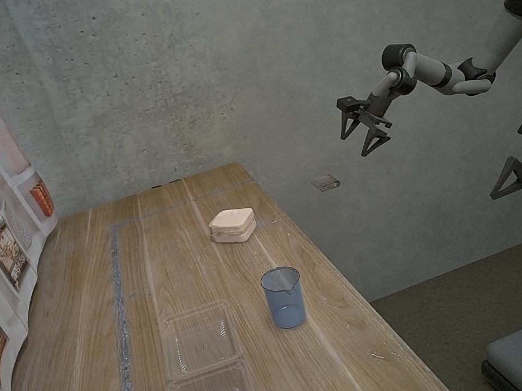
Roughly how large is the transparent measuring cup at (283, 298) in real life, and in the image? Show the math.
Actual size ≈ 11.4 cm
Edge pixels: (278, 267), (289, 329)
Size in the image = √((289 - 278)² + (329 - 267)²) = 63 px
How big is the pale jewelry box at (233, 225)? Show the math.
Actual size ≈ 12.7 cm
Edge pixels: (209, 228), (256, 224)
Size in the image = √((256 - 209)² + (228 - 224)²) = 47 px
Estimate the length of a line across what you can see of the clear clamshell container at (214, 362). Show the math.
Actual size ≈ 14.5 cm
Edge pixels: (162, 356), (242, 349)
Size in the image = √((242 - 162)² + (356 - 349)²) = 80 px
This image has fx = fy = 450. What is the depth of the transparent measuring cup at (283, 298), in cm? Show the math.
Depth = focal length · actual size / size in the image = 450 · 11.4 / 63 = 81.4 cm
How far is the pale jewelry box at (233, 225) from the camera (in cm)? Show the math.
Depth = focal length · actual size / size in the image = 450 · 12.7 / 47 = 121.6 cm
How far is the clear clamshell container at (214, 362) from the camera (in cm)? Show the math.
Depth = focal length · actual size / size in the image = 450 · 14.5 / 80 = 81.6 cm
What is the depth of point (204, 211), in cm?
136.8
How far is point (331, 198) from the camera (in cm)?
185.9
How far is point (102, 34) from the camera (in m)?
1.431
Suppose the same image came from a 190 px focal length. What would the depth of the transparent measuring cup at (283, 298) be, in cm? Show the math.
Depth = focal length · actual size / size in the image = 190 · 11.4 / 63 = 34.4 cm
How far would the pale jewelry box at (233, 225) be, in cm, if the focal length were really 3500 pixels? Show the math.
Depth = focal length · actual size / size in the image = 3500 · 12.7 / 47 = 945.7 cm
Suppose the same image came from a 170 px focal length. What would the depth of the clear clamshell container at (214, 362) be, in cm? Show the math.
Depth = focal length · actual size / size in the image = 170 · 14.5 / 80 = 30.8 cm
